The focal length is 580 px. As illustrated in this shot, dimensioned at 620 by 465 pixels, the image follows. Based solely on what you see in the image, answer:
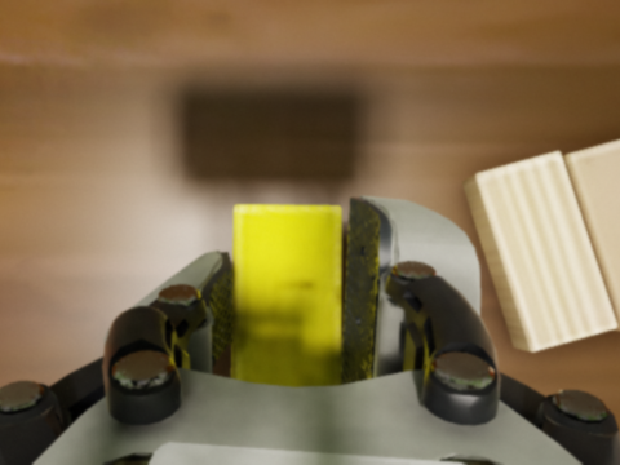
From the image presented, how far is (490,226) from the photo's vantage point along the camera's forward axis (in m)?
0.193

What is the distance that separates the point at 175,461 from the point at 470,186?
0.155m

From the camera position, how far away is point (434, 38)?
21.2 centimetres

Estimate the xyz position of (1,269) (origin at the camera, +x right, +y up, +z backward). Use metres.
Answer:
(-0.106, -0.013, -0.194)

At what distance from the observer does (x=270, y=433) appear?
0.245 feet

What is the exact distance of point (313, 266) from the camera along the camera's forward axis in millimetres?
155

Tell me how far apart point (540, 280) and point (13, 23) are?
200 millimetres

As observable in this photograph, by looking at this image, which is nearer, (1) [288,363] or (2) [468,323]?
(2) [468,323]

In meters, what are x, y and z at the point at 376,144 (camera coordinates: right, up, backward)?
(0.023, 0.031, -0.207)

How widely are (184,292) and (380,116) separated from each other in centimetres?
12.2

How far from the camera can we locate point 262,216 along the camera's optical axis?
0.156 metres

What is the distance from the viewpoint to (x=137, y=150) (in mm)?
201

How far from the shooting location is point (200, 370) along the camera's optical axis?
11.1 cm

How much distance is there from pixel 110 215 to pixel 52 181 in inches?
0.93

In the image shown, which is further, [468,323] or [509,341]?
[509,341]

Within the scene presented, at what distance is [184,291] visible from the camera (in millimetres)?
109

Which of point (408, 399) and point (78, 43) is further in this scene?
point (78, 43)
